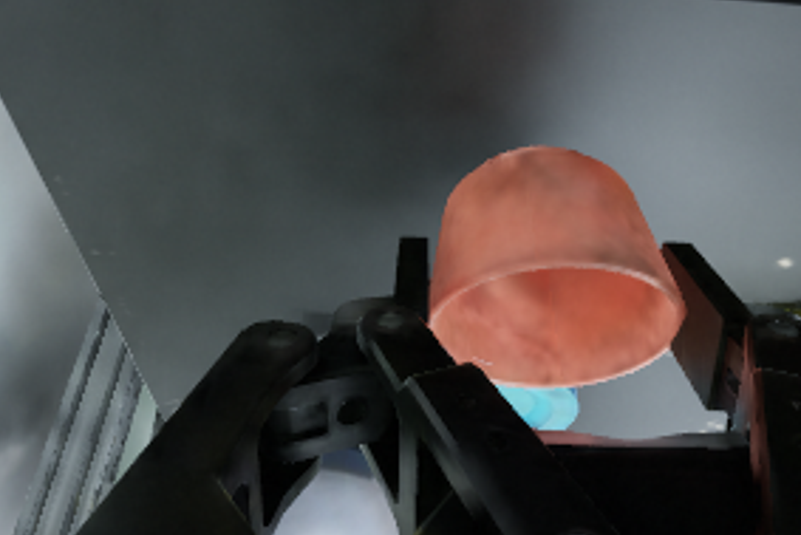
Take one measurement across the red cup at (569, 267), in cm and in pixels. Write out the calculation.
Actual size ≈ 5.0 cm
Edges: (433, 267), (667, 267)
Apparent size = 667 − 433 = 234 px
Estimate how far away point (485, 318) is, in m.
0.180
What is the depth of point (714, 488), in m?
0.088
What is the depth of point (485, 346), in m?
0.176
